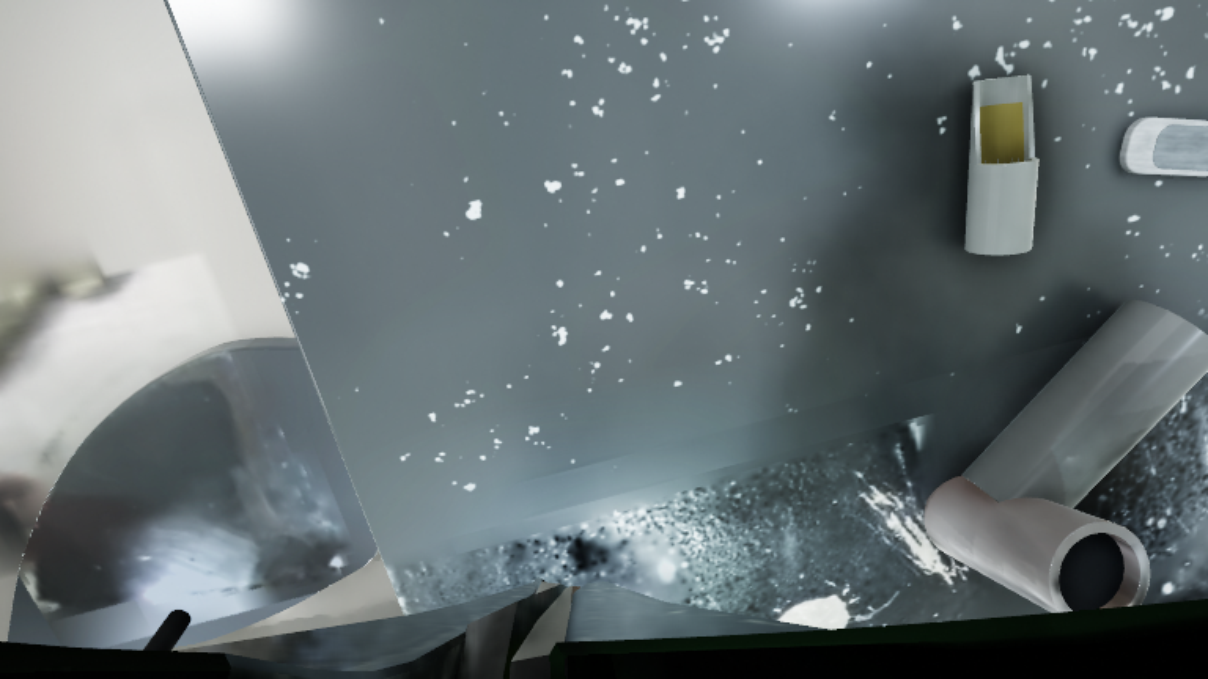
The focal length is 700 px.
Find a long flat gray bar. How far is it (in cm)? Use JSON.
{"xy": [1182, 146], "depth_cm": 25.3}
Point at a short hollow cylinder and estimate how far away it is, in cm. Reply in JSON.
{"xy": [991, 120], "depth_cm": 24.6}
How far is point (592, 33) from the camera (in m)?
0.226
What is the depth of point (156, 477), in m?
0.478
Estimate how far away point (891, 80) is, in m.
0.241
